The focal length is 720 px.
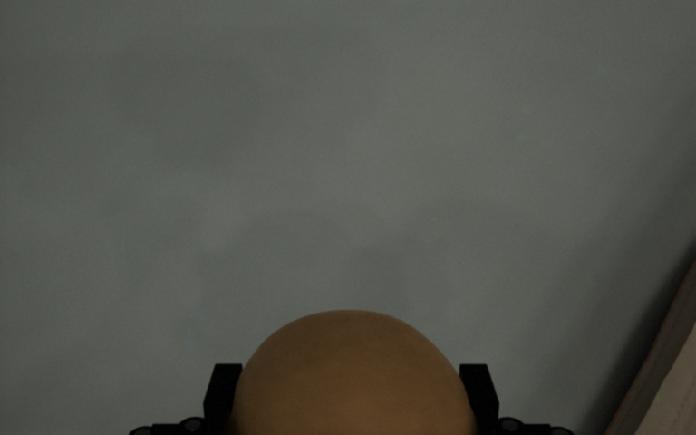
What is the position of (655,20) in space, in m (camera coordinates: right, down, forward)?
(0.150, -0.096, 0.352)

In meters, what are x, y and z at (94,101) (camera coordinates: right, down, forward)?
(-0.105, -0.048, 0.299)

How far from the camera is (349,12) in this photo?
0.331 metres

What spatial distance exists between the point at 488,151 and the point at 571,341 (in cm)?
8.7

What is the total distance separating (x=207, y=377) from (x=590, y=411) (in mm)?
146

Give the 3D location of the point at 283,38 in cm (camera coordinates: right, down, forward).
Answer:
(-2.9, -8.0, 32.1)

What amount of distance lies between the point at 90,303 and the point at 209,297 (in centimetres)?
4.4

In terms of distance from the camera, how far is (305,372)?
154 millimetres

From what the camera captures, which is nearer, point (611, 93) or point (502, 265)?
point (502, 265)

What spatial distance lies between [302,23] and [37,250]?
149 mm

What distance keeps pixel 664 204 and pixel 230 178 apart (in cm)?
18.7

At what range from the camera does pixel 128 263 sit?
0.276 meters

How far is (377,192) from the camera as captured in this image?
300mm

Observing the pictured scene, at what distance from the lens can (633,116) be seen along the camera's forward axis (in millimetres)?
330

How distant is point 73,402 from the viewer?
256 mm

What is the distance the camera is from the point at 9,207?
0.913 ft

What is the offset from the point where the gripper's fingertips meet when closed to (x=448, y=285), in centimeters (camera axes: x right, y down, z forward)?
(4.0, -1.7, 10.7)

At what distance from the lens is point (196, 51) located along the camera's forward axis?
1.029ft

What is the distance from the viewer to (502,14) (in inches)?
13.44

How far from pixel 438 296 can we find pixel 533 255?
0.149 feet

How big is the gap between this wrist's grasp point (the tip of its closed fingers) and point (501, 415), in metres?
0.112

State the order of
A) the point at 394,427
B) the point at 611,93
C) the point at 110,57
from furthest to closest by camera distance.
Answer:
the point at 611,93 → the point at 110,57 → the point at 394,427

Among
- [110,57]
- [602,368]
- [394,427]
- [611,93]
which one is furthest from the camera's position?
[611,93]

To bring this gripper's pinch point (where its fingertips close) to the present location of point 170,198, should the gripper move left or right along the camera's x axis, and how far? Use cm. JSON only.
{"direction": "left", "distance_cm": 7.1}

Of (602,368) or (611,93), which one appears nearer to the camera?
(602,368)

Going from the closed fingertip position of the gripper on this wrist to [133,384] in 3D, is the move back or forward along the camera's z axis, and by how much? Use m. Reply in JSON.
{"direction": "forward", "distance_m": 0.078}

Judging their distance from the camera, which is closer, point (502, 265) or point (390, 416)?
point (390, 416)
